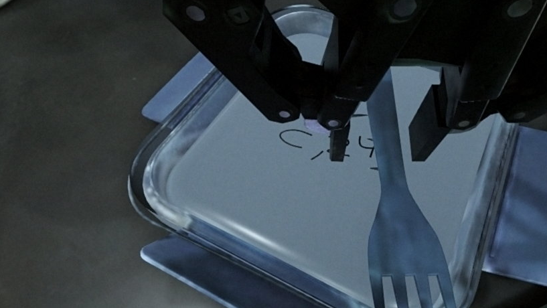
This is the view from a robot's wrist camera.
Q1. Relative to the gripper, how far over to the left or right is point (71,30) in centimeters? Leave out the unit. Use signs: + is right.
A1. -21.1

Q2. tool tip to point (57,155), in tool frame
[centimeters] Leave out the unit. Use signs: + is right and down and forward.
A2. (-17.7, +0.1, +1.2)

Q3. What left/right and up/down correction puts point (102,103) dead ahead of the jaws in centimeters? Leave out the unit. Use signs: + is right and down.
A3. (-16.4, -3.7)

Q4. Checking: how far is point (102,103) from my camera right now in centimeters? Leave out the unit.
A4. 19.9

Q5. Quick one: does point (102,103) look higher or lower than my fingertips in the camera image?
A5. higher

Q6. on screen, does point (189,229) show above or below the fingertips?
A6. below

